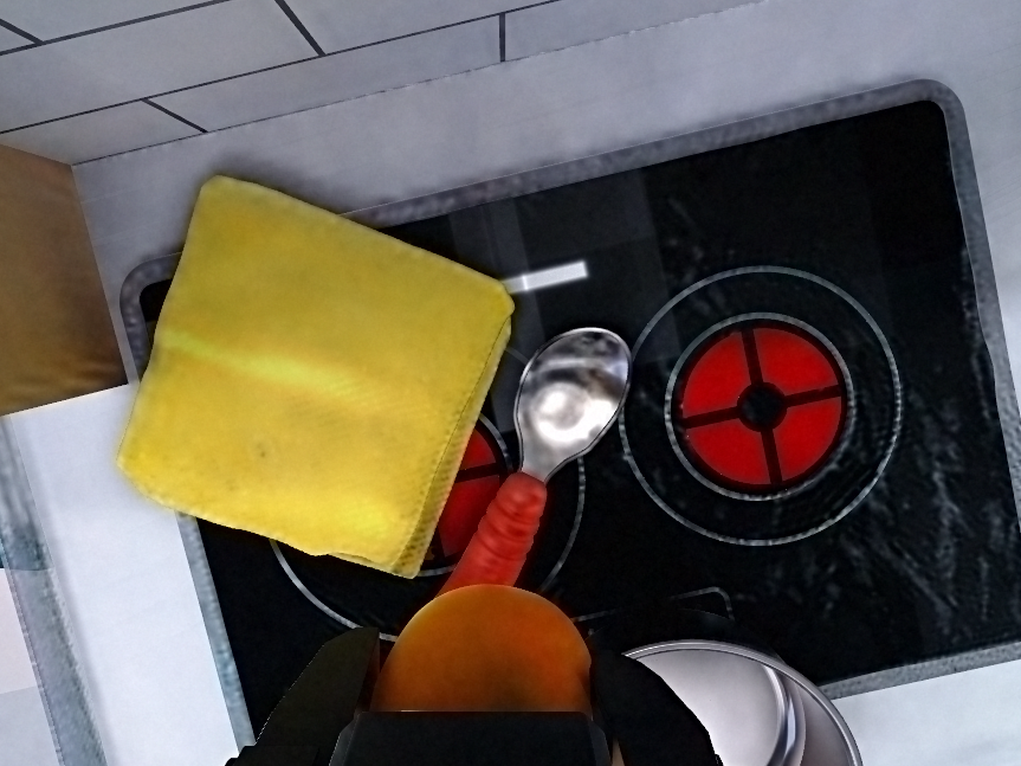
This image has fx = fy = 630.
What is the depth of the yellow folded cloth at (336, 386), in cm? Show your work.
Actual span: about 10.5 cm
Opposite edges: (156, 327), (473, 431)
Span in pixels = sqrt((473 - 156)^2 + (431 - 327)^2) = 334 px
Distance from the camera = focal length * actual span / span in pixels = 630 * 10.5 / 334 = 19.8 cm
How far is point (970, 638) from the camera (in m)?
0.206
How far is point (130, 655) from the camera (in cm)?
21.4
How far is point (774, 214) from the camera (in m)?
0.198
